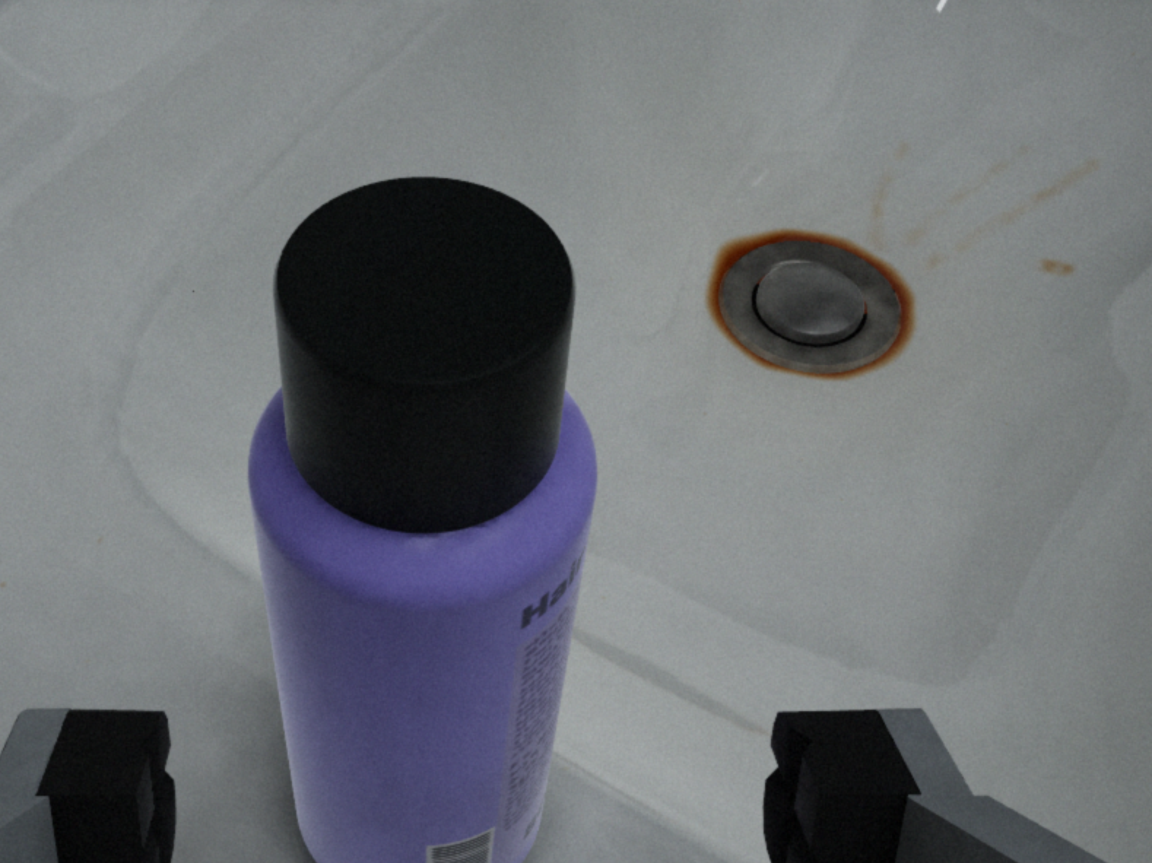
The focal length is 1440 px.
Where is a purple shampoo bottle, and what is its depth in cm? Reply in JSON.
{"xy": [370, 673], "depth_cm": 16.8}
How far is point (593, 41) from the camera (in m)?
0.442
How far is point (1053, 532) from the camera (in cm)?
41.2
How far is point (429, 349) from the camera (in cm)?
13.7
